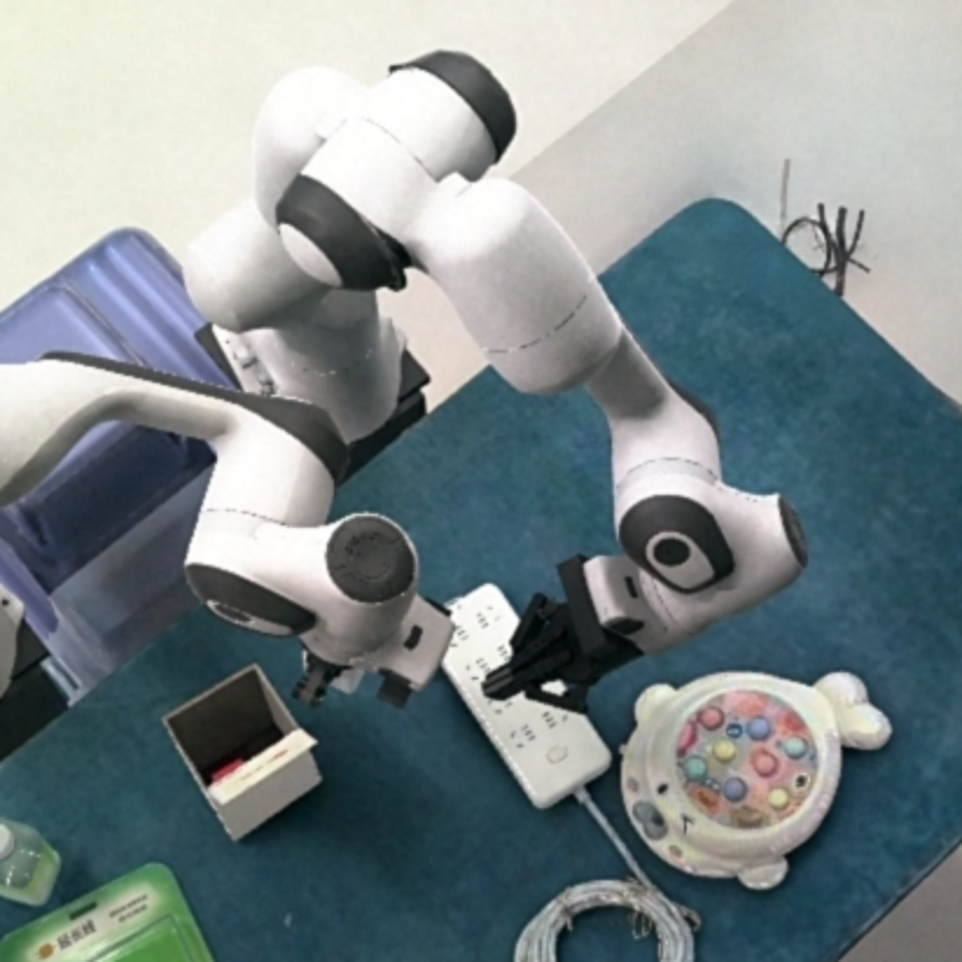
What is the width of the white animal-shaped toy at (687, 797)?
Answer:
Close to 22 cm.
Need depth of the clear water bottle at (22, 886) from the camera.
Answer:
Estimated at 206 cm.
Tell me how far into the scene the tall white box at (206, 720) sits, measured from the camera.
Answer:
I'd say 208 cm.
